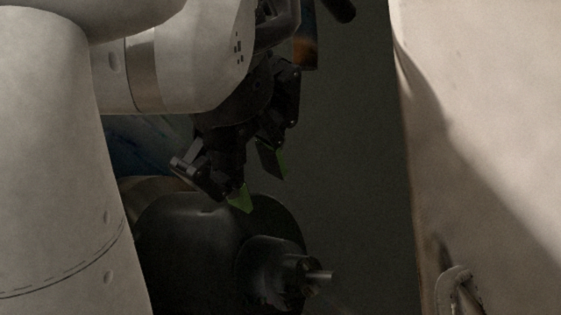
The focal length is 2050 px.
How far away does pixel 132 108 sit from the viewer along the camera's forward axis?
1440 millimetres

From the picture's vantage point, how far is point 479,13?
1.38m

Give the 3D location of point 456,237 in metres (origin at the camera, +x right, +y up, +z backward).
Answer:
(0.122, -0.056, -1.421)

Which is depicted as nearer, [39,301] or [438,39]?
[39,301]

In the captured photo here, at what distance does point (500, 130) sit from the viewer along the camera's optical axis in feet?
4.54

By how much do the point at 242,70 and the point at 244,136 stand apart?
19.1 centimetres

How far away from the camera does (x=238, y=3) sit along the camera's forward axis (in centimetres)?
143.2

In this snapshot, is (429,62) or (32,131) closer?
(32,131)

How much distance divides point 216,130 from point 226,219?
40.7 centimetres

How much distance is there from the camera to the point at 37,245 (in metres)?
0.99

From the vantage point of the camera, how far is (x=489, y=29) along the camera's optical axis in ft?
4.51

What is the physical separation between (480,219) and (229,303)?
0.64 metres

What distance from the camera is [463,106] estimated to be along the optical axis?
1.40 meters

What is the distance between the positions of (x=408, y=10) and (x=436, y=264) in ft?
0.59

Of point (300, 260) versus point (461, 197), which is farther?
point (300, 260)

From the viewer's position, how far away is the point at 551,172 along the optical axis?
136.3 cm

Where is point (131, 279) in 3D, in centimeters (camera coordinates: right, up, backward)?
(-7.6, -6.2, -104.5)
